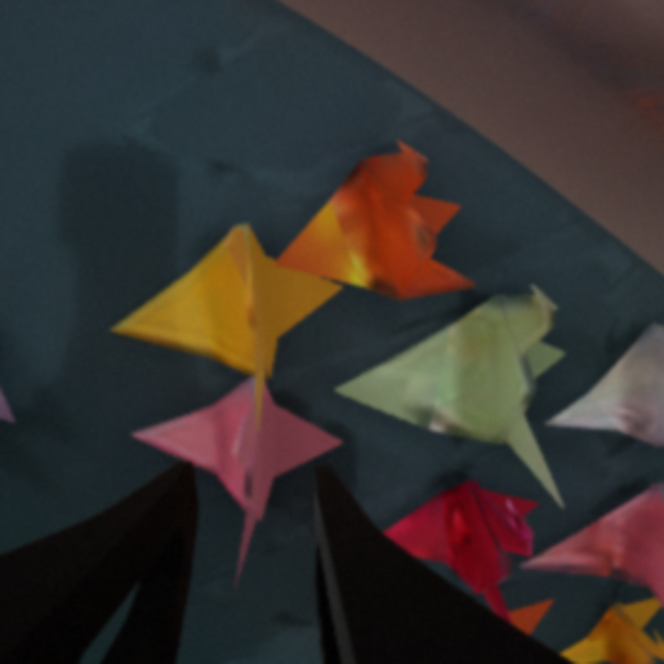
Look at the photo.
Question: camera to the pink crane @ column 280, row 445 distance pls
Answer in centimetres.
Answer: 14.2 cm

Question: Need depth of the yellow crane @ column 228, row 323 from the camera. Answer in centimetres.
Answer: 13.3 cm

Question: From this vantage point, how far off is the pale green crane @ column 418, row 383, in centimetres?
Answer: 14.0 cm

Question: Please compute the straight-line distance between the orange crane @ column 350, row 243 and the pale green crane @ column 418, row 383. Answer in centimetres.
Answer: 4.0 cm

